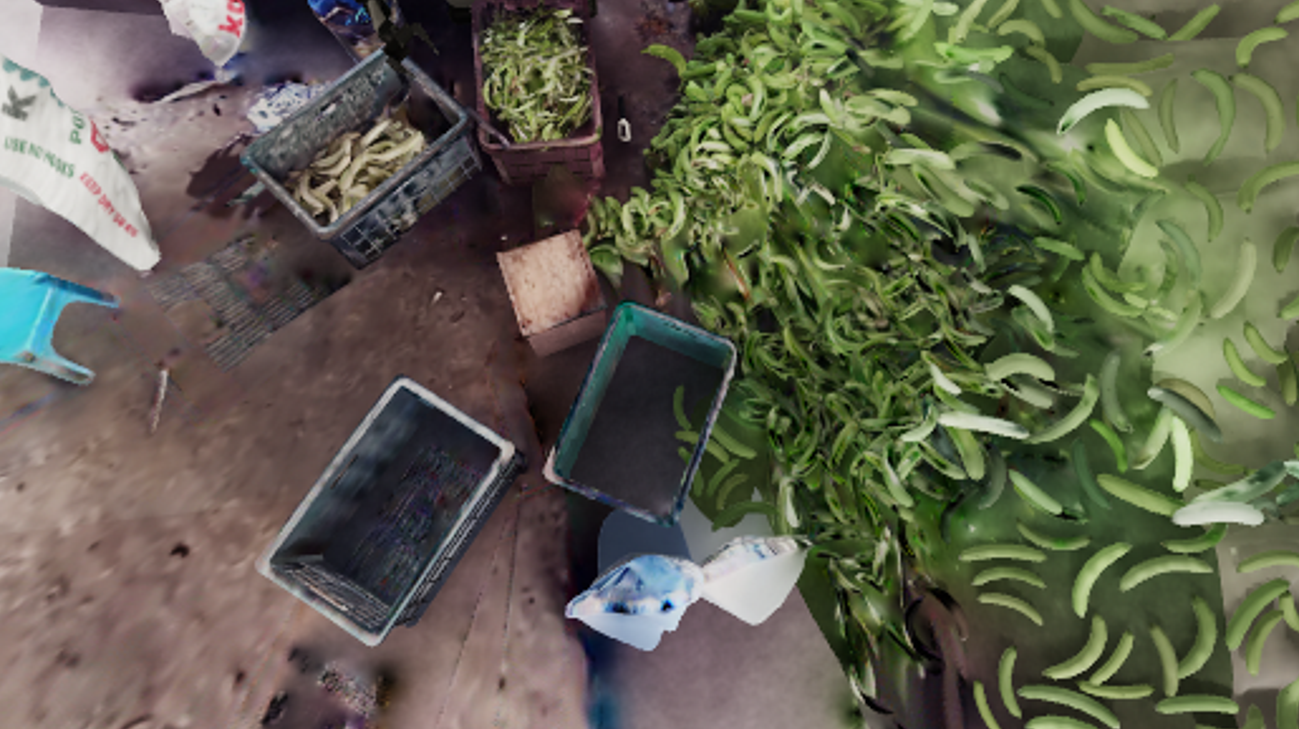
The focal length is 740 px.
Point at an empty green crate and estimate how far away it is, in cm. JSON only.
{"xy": [646, 361], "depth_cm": 229.7}
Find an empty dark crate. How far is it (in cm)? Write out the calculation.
Location: (414, 435)
Endpoints: (326, 466), (461, 559)
Size in pixels = √((461 − 326)² + (559 − 466)²) = 164 px
Physical size ≈ 45.9 cm
Distance = focal length × physical size / size in pixels = 740 × 45.9 / 164 = 207.1 cm
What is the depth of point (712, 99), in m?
2.38
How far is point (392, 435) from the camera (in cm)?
205.5
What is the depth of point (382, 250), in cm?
230.8
